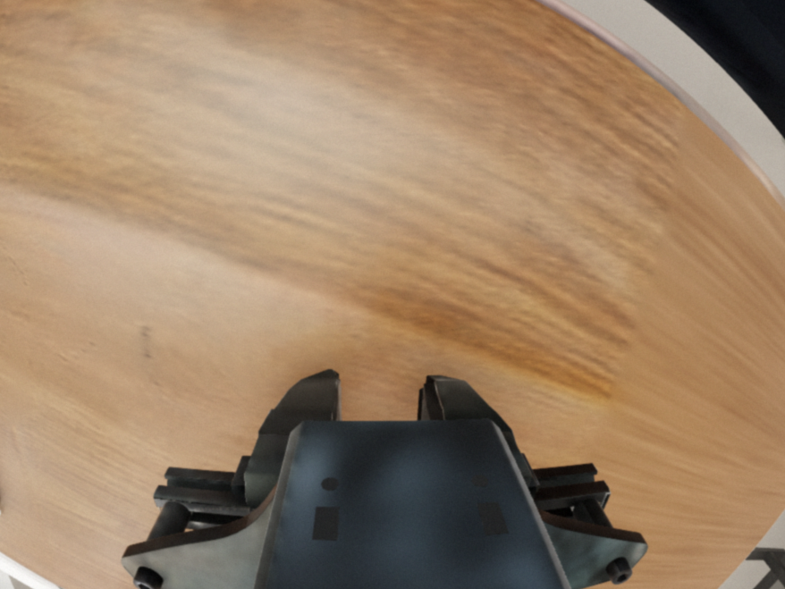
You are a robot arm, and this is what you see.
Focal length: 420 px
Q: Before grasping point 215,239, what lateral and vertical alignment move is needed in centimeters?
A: Left 5.3 cm, then up 4.7 cm
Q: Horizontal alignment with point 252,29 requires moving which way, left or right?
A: Left
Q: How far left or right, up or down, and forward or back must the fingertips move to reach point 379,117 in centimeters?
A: Right 0.0 cm, then up 8.4 cm, then forward 2.7 cm
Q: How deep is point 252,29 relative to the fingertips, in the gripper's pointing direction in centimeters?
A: 2.7 cm
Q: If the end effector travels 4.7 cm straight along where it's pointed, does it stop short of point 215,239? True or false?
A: False
